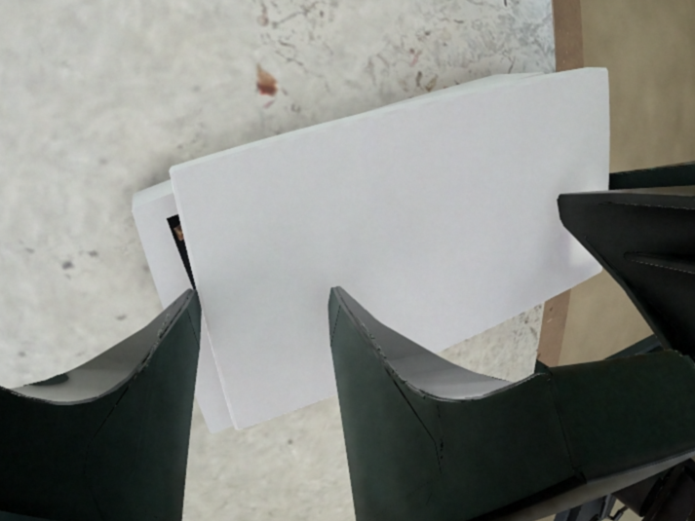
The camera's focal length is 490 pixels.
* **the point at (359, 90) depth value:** 0.201 m
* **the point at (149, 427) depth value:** 0.087 m
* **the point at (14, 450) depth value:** 0.038 m
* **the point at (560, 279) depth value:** 0.203 m
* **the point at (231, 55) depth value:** 0.175 m
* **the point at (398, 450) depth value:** 0.080 m
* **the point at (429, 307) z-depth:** 0.176 m
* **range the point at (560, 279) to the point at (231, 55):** 0.168 m
